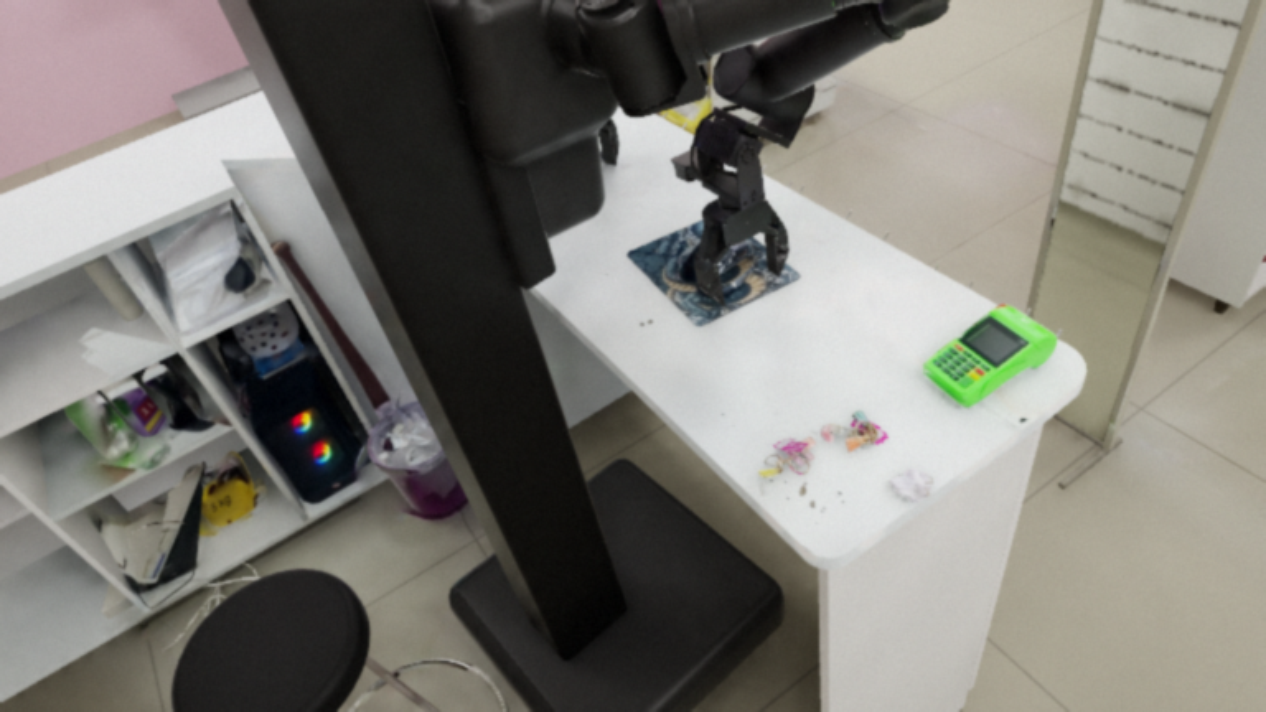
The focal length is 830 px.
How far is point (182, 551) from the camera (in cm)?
226.1
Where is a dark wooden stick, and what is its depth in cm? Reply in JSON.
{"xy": [365, 373], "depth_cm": 225.2}
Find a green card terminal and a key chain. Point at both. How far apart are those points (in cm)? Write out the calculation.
Green card terminal: at (989, 355), depth: about 102.8 cm
Key chain: at (859, 419), depth: about 102.6 cm
Gap across the image: about 18.0 cm
Depth gap = 102.8 - 102.6 = 0.2 cm
Distance = sqrt(gap across the image^2 + depth gap^2) = sqrt(18.0^2 + 0.2^2) = 18.0 cm
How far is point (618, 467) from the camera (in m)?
2.094
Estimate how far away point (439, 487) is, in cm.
226.6
